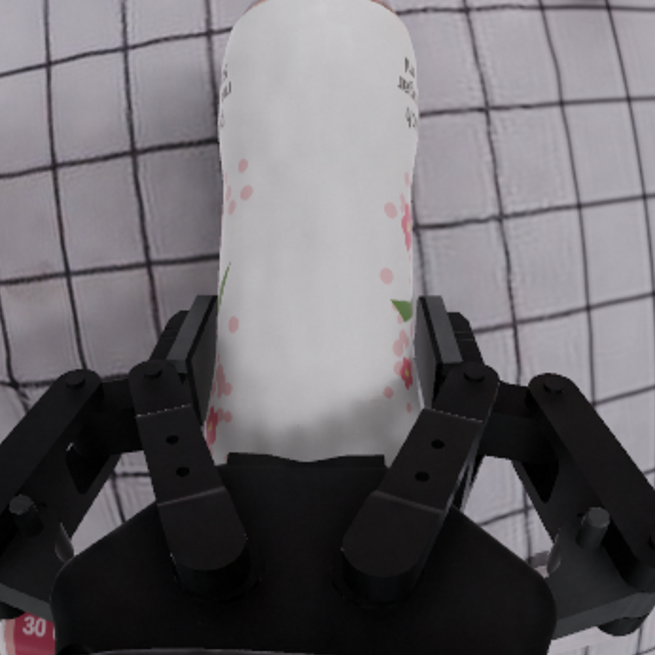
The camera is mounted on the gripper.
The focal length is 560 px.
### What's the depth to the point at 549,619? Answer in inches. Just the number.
3

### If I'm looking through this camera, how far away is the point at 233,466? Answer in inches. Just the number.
4

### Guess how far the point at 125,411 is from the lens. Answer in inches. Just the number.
5

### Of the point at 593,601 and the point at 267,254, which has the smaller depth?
point at 593,601

